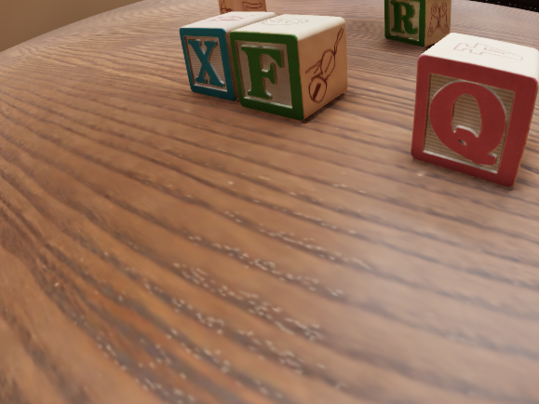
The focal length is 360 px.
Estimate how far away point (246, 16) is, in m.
0.14
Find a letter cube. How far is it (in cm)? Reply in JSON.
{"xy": [428, 21], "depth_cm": 18.0}
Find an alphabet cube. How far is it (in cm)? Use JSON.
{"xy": [292, 55], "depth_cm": 10.8}
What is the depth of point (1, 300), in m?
0.06
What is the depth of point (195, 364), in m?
0.05
